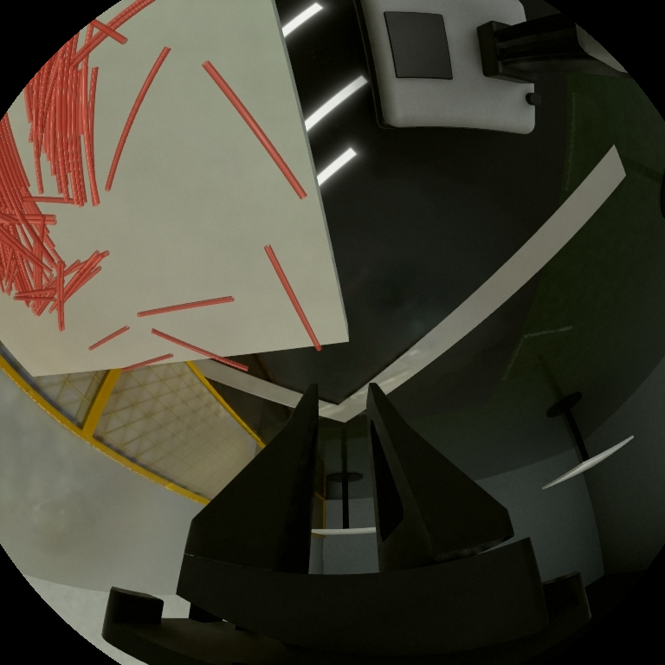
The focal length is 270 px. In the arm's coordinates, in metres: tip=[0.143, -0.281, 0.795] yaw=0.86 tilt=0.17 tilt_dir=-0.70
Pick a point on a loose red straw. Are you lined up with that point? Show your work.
Loose red straw: at (266, 142)
Spot straight below the gripper: (333, 149)
Error right in the image ≈ -0.046 m
Error up in the image ≈ 0.086 m
Image right, in the arm's axes = (cos(yaw), sin(yaw)) = (cos(0.86), sin(0.86)) = (0.652, 0.758)
Image up, in the arm's axes = (-sin(yaw), cos(yaw)) = (-0.758, 0.652)
Move = error right · image right + error up · image up = -0.046 · (0.652, 0.758) + 0.086 · (-0.758, 0.652) = (-0.095, 0.021) m
Target = tip + move = (0.143, -0.281) + (-0.095, 0.021) = (0.048, -0.260) m
Length of the move = √((-0.095)² + 0.021²) = 0.097 m
Lined up (within 0.02 m)? 0.097 ≥ 0.02, so no
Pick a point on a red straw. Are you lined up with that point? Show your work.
Red straw: at (78, 179)
Spot straight below the gripper: (333, 149)
Error right in the image ≈ -0.218 m
Error up in the image ≈ 0.100 m (measured in the arm's xy plane; from this camera angle, the point appears below the landing spot)
Image right, in the arm's axes = (cos(yaw), sin(yaw)) = (cos(0.86), sin(0.86)) = (0.652, 0.758)
Image up, in the arm's axes = (-sin(yaw), cos(yaw)) = (-0.758, 0.652)
Move = error right · image right + error up · image up = -0.218 · (0.652, 0.758) + 0.100 · (-0.758, 0.652) = (-0.218, -0.100) m
Target = tip + move = (0.143, -0.281) + (-0.218, -0.100) = (-0.075, -0.381) m
Length of the move = √((-0.218)² + (-0.100)²) = 0.240 m
Lined up (within 0.02 m)? 0.240 ≥ 0.02, so no
